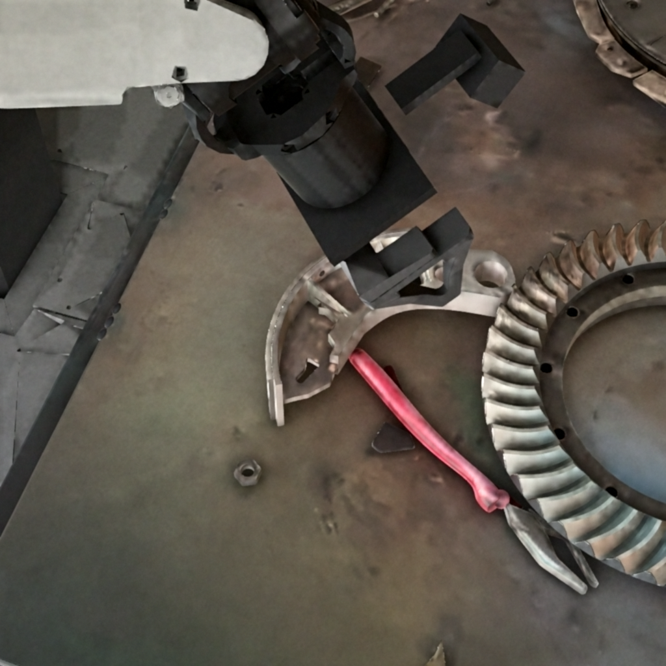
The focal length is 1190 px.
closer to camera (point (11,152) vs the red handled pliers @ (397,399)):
the red handled pliers @ (397,399)
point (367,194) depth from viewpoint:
0.62 m
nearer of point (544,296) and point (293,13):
point (293,13)
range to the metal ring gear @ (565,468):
0.73 m
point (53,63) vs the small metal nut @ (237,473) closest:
point (53,63)
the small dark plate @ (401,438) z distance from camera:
0.79 m
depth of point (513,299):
0.82 m
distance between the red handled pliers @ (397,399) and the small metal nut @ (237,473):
0.12 m
